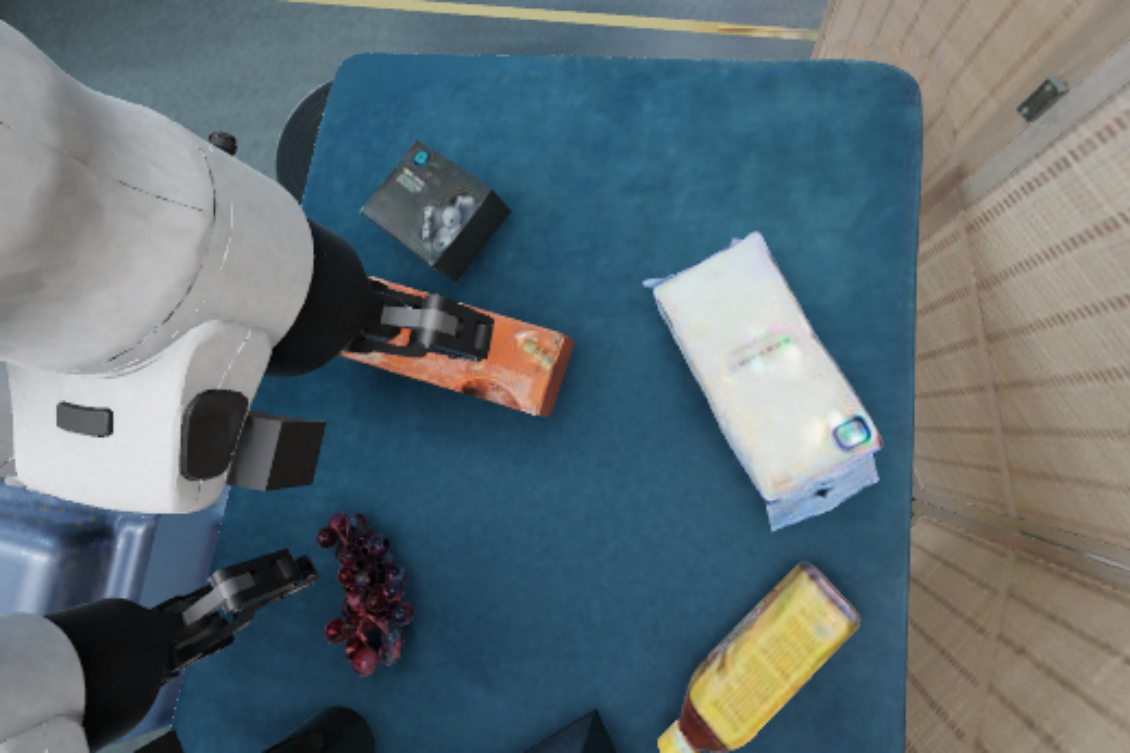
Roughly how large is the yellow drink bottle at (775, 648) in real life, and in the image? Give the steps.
Real size ≈ 17.8 cm
Opposite edges: (686, 741), (835, 587)
Size in the image = √((835 − 686)² + (741 − 587)²) = 214 px
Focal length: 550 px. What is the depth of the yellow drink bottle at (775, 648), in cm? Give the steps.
Depth = focal length × real size / size in the image = 550 × 17.8 / 214 = 45.7 cm
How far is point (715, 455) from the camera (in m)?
0.54
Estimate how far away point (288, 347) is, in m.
0.22
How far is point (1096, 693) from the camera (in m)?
0.54
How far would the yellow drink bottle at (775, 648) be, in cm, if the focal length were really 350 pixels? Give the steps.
Depth = focal length × real size / size in the image = 350 × 17.8 / 214 = 29.1 cm
